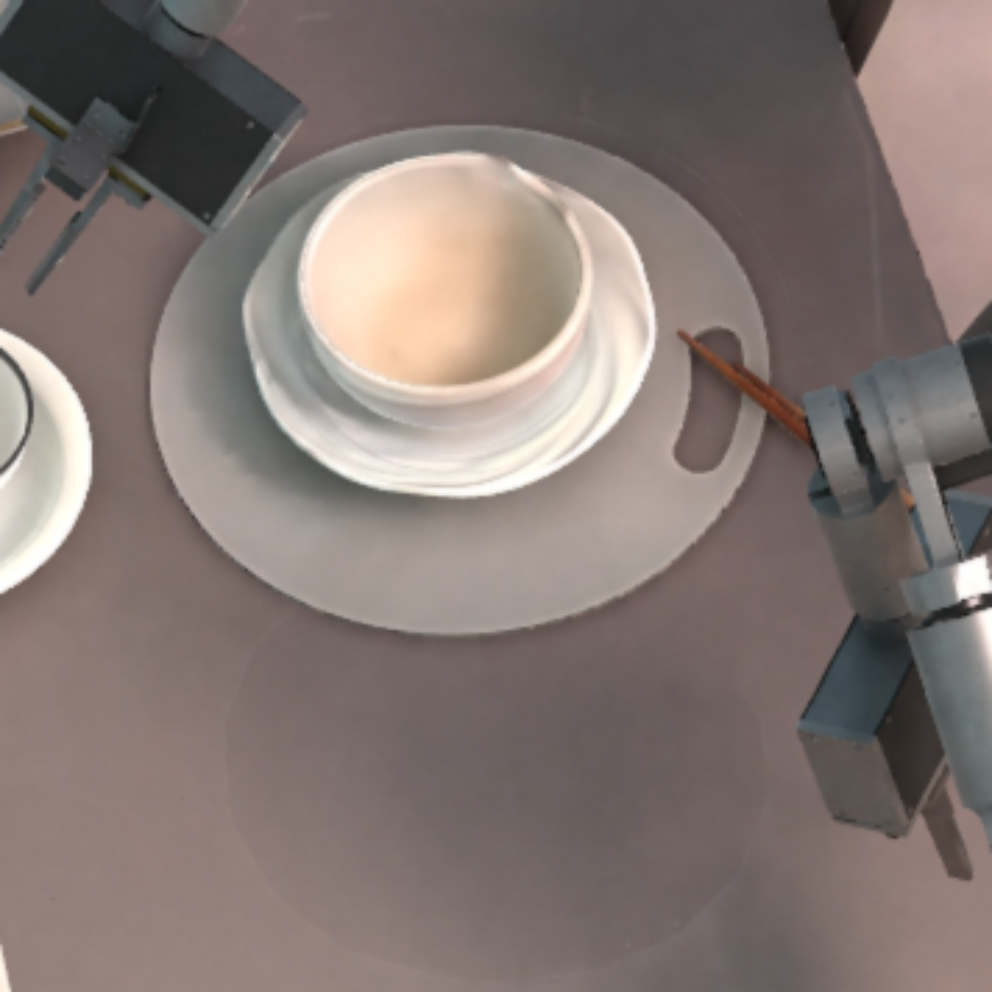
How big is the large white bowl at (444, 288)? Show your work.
True size ≈ 15.9 cm
Edge pixels: (296, 292), (590, 292)
Size in pixels = 590 - 296 = 294 px
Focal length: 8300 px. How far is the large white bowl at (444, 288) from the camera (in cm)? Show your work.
Depth = focal length * true size / size in pixels = 8300 * 15.9 / 294 = 448.9 cm
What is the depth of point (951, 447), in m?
4.01
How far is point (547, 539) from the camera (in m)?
4.49
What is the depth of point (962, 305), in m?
5.49
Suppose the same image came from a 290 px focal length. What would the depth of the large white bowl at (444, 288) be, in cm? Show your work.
Depth = focal length * true size / size in pixels = 290 * 15.9 / 294 = 15.7 cm
